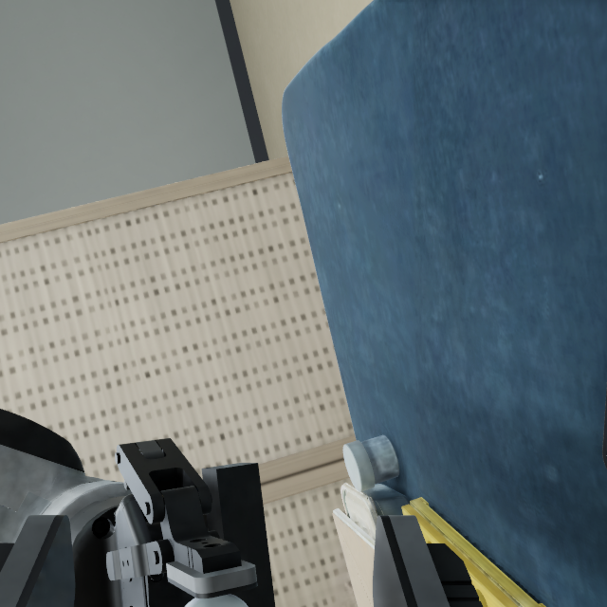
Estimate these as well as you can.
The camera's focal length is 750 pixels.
**Question:** Which way should the end effector shift to line up with the spot at (117, 575), left or right?
(a) left
(b) right
**Answer:** a

**Question:** What forward advance puts the fingertips level with the spot at (117, 575)?
(a) 610 mm
(b) 300 mm
(c) 147 mm
**Answer:** c

